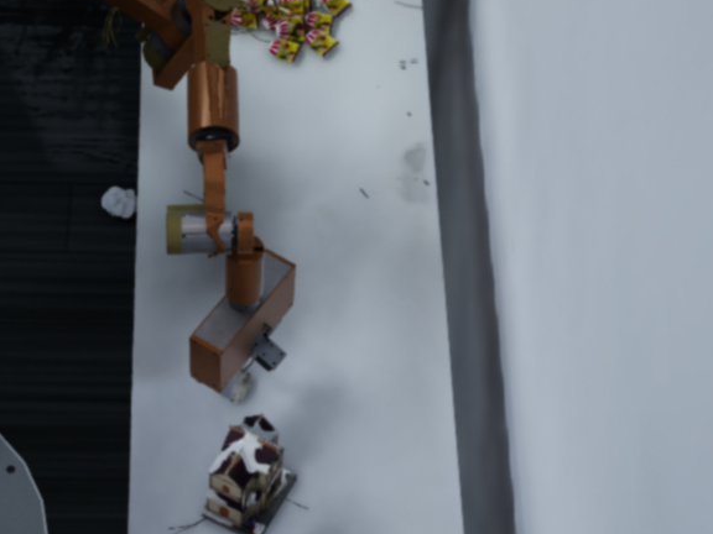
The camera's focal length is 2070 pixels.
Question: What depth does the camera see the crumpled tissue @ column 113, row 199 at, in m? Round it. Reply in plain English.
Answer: It's about 3.6 m away.

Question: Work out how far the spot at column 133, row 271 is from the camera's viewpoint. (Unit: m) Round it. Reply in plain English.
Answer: It's about 3.6 m away.

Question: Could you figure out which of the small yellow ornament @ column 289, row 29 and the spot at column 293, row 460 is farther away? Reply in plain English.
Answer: The small yellow ornament @ column 289, row 29 is more distant.

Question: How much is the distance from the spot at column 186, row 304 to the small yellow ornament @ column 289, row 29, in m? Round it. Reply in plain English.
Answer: That's roughly 0.5 m.

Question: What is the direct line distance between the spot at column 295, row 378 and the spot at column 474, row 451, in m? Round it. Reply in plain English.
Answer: Roughly 0.5 m.

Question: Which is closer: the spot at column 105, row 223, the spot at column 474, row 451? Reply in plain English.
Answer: Pretty sure it's the spot at column 474, row 451.

